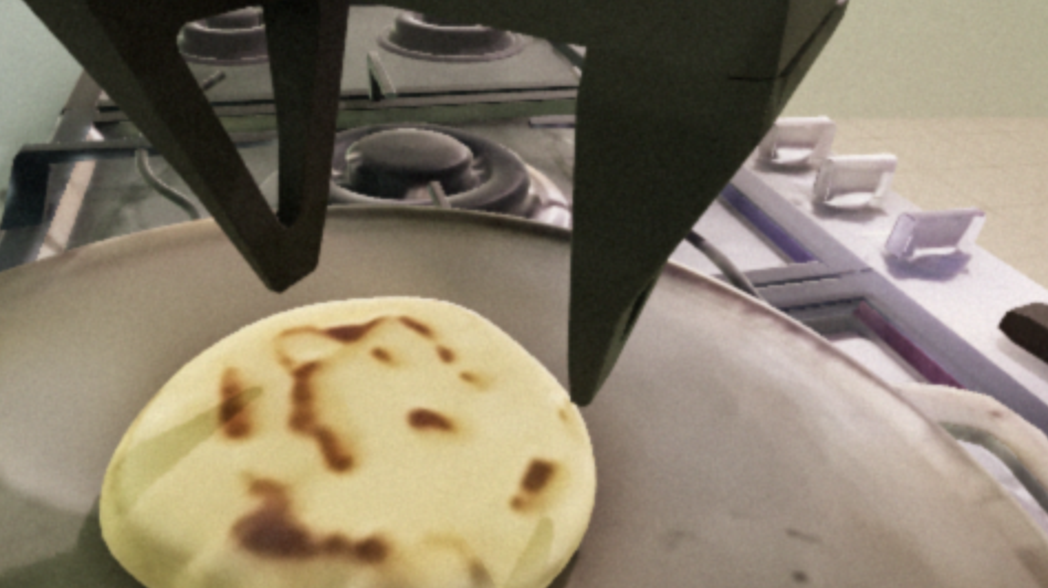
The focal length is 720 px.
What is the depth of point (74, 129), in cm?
41.1
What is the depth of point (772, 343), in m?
0.223
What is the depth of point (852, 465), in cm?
18.4
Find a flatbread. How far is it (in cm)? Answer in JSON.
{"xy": [231, 476], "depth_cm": 14.8}
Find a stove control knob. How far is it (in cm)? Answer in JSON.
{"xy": [927, 233], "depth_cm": 34.0}
